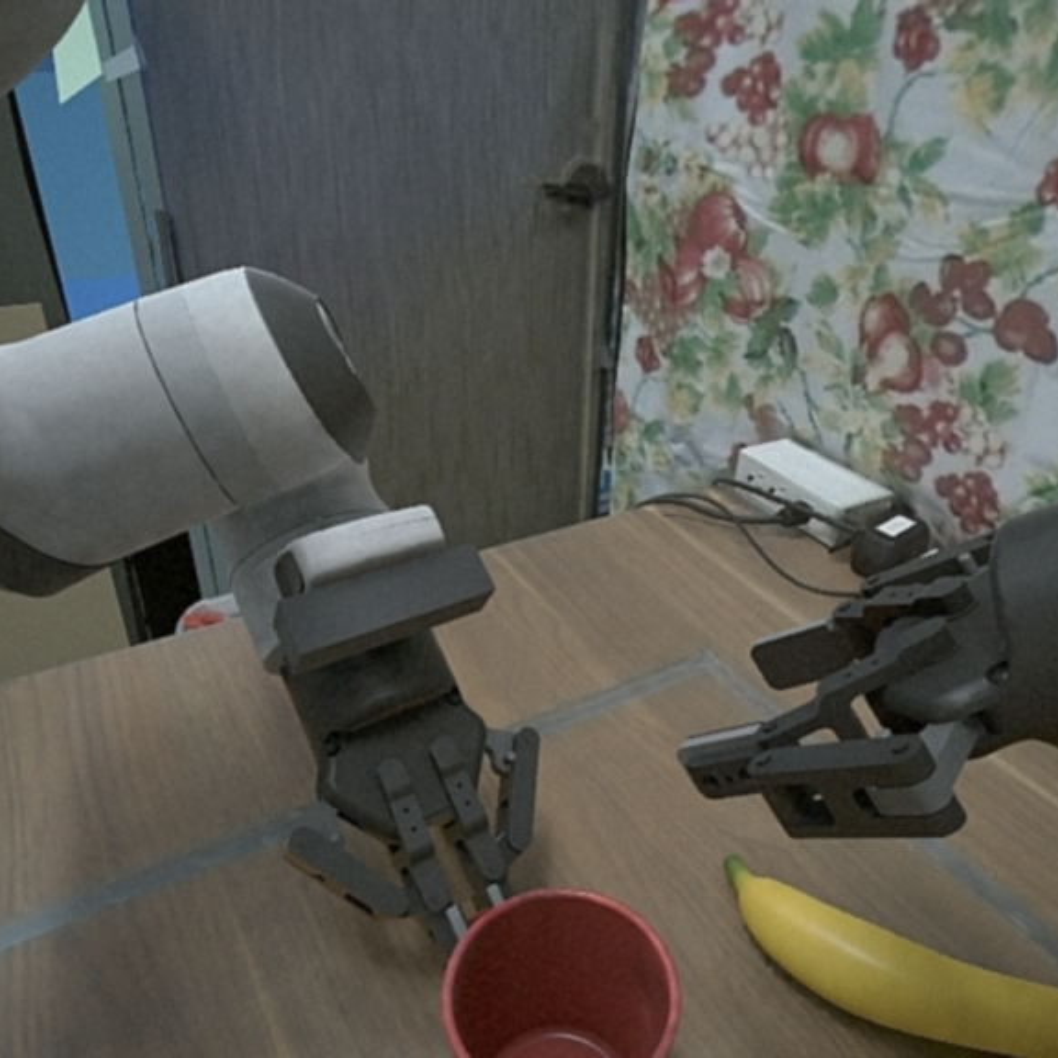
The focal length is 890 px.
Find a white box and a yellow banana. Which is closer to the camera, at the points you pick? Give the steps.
White box: at (787, 482), depth: about 83.7 cm
Yellow banana: at (897, 976), depth: about 40.7 cm
Compare the depths: 40.7 < 83.7
Answer: yellow banana
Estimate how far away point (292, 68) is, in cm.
158.2
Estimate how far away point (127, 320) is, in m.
0.35
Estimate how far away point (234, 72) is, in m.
1.53
